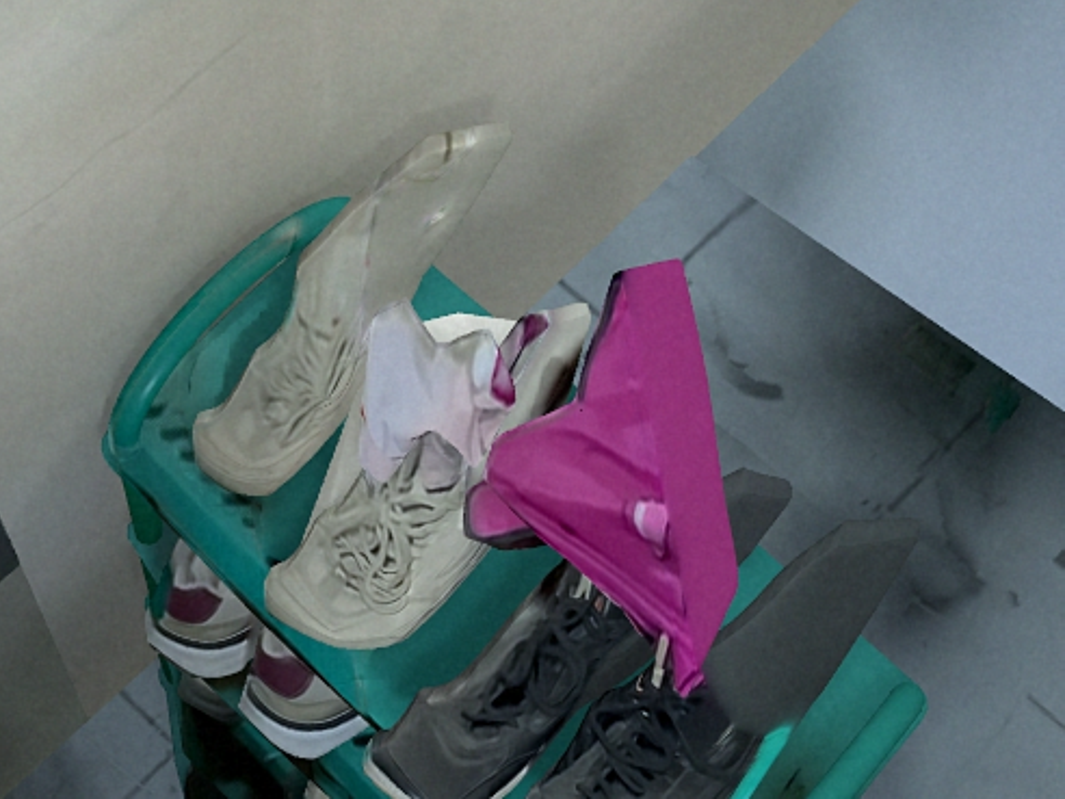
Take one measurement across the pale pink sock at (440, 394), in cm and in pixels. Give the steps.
Physical span ≈ 10.1 cm
Opposite edges: (363, 385), (515, 404)
Apparent span = sqrt((515 - 363)^2 + (404 - 385)^2) = 153 px
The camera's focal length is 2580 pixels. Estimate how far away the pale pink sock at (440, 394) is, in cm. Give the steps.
Depth = focal length * physical span / apparent span = 2580 * 10.1 / 153 = 170.3 cm
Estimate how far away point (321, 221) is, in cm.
180.3
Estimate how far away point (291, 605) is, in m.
1.716
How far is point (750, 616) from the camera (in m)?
1.632
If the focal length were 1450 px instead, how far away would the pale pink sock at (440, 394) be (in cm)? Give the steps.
Depth = focal length * physical span / apparent span = 1450 * 10.1 / 153 = 95.7 cm
